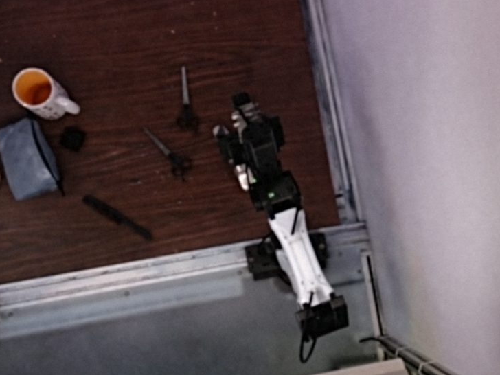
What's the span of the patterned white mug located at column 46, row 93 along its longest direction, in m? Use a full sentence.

The maximum extent of the patterned white mug located at column 46, row 93 is roughly 0.13 m.

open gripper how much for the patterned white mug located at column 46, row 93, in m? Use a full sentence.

Side to side, the width of the patterned white mug located at column 46, row 93 is about 0.08 m.

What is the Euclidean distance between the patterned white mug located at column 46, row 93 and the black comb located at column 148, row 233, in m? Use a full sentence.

The direct distance between the patterned white mug located at column 46, row 93 and the black comb located at column 148, row 233 works out to 0.41 m.

